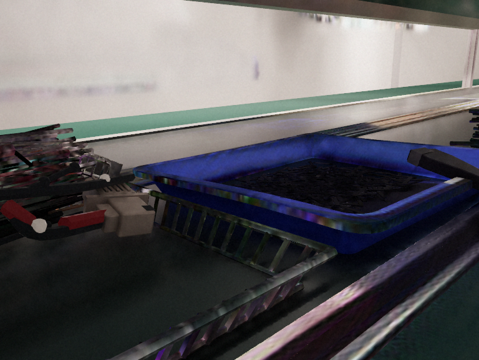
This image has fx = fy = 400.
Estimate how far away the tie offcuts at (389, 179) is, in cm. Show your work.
Real span ≈ 6.9 cm
Edge pixels: (360, 179), (422, 181)
Span in pixels = √((422 - 360)² + (181 - 179)²) = 62 px
Depth = focal length · real span / span in pixels = 400 · 6.9 / 62 = 44.5 cm
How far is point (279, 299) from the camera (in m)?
0.246
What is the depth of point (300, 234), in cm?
31.8
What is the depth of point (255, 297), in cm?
20.7
